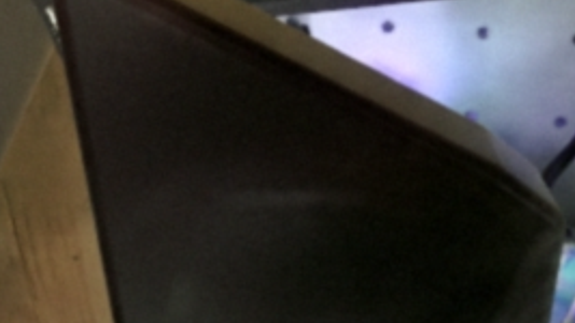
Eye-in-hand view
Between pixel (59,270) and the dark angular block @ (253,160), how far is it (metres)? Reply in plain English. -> Approximately 1.371 m.
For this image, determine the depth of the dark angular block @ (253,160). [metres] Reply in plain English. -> The depth is 0.147 m.
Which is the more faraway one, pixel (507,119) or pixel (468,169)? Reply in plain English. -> Pixel (507,119) is further.
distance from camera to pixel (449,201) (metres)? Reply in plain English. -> 0.147 m from the camera.
